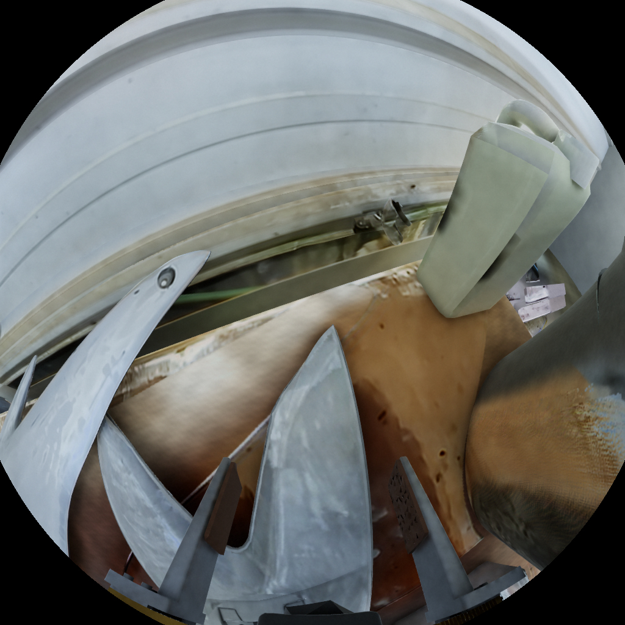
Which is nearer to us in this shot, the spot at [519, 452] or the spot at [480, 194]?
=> the spot at [519, 452]
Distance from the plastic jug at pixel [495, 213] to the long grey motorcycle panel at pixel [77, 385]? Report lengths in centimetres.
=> approx. 38.1 cm
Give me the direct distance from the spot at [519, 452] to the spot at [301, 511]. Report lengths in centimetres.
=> approx. 14.2 cm
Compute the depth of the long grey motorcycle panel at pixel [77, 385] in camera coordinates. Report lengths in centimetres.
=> approx. 14.1 cm
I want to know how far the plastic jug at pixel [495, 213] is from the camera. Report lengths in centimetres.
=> approx. 12.2 cm
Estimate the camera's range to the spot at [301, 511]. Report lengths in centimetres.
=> approx. 11.3 cm
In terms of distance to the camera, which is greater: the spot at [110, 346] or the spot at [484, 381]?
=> the spot at [484, 381]
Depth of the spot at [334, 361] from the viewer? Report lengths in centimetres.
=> approx. 18.5 cm
